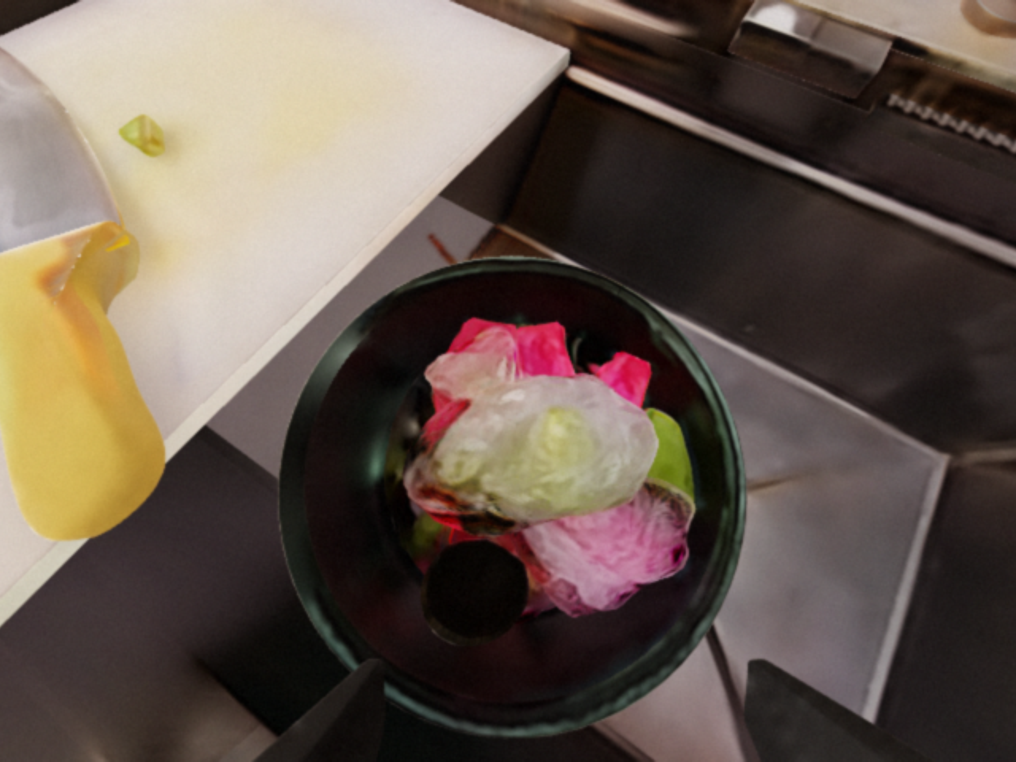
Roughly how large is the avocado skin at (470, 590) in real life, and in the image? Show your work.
Real span ≈ 5.6 cm
Opposite edges: (432, 561), (514, 623)
Span in pixels = √((514 - 432)² + (623 - 561)²) = 103 px
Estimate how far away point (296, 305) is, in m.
0.15
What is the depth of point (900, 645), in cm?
27.2
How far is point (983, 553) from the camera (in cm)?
26.3
